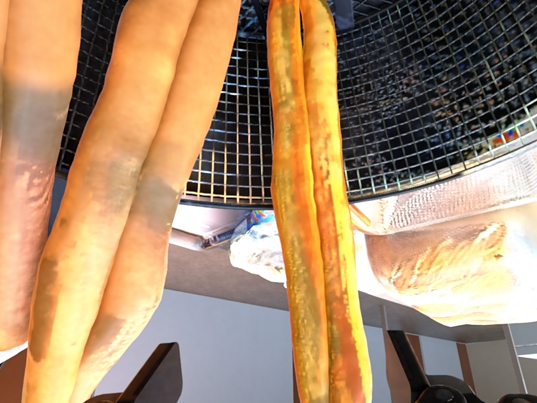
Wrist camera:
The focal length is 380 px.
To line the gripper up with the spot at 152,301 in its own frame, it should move 97 mm left and 21 mm down.
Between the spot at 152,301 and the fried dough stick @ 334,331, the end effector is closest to the fried dough stick @ 334,331.
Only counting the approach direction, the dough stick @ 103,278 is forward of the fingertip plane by 87 mm.
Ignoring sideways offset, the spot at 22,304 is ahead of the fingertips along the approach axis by 77 mm.
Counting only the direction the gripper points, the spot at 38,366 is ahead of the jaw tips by 62 mm.
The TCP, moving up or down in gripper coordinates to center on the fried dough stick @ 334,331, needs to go 46 mm down.
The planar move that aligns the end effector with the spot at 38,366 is 152 mm left and 46 mm down.
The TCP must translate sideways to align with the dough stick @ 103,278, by 124 mm left.
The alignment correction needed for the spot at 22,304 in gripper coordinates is 169 mm left and 13 mm down.
